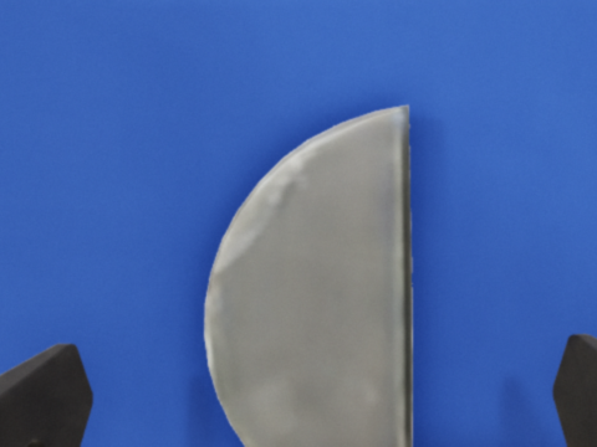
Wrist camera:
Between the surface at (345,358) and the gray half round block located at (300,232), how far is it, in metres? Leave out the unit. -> 0.031
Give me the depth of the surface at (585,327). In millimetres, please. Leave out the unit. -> 137
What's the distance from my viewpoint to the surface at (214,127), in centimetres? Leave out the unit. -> 13.2
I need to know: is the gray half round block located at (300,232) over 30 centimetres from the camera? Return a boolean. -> false
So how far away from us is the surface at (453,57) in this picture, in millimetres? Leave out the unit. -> 129
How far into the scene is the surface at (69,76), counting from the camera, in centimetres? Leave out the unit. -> 13.1
